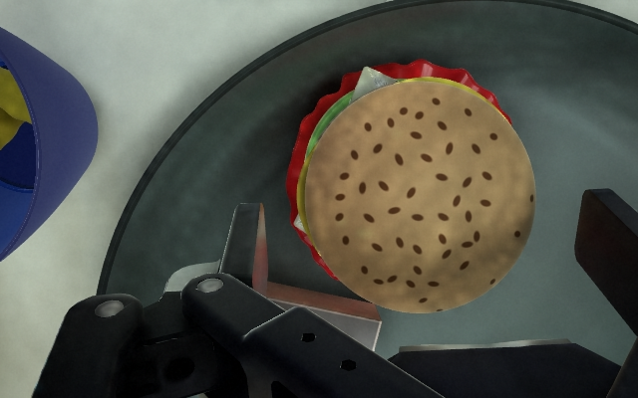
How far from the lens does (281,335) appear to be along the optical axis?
0.313ft

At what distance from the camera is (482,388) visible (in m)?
0.093

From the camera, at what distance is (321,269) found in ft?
0.748

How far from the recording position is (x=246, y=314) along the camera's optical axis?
107 mm

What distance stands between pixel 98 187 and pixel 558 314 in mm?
183

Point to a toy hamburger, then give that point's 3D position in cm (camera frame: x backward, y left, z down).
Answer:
[462,185], at (-15.3, -3.6, -0.3)

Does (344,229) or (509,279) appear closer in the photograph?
(344,229)

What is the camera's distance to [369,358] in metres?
0.090

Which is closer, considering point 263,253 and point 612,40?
point 263,253

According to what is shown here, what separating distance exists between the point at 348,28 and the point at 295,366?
0.124m

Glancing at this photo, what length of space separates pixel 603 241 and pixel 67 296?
0.192m

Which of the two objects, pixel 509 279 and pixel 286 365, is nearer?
pixel 286 365

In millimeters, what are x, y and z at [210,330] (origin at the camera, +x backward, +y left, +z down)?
(-109, 20, 24)

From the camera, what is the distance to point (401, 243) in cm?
15.6

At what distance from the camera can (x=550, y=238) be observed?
227 mm

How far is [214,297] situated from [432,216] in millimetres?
65

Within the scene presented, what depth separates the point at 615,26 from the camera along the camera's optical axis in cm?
18.4

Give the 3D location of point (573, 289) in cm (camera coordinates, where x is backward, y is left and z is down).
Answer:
(-23.1, -9.8, 3.5)
